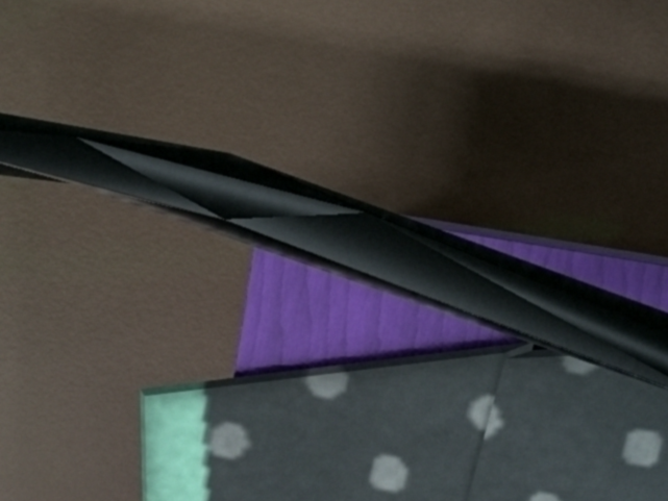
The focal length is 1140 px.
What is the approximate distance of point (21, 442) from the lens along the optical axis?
35.1cm

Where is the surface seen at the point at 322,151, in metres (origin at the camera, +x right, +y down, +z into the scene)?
(-0.004, -0.029, 0.344)

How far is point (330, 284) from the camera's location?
0.807ft

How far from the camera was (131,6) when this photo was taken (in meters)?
0.335

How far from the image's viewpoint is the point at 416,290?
0.078 meters

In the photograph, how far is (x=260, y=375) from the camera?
0.245 meters

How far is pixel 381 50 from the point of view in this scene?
34.1cm

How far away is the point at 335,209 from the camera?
3.07 inches

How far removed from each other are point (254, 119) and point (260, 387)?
0.119 metres

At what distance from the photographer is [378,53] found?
341 mm

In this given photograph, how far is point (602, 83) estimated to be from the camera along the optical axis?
34.5 centimetres

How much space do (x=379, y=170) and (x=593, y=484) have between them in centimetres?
12.9

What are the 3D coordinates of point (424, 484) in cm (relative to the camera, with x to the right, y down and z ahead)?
(2.0, 5.1, 24.8)

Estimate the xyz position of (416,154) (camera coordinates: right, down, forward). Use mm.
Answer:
(24, -28, 345)

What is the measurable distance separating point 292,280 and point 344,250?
16.8 cm

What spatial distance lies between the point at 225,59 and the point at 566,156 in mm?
105

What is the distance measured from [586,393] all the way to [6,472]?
0.634ft

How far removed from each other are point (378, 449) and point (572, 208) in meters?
0.132
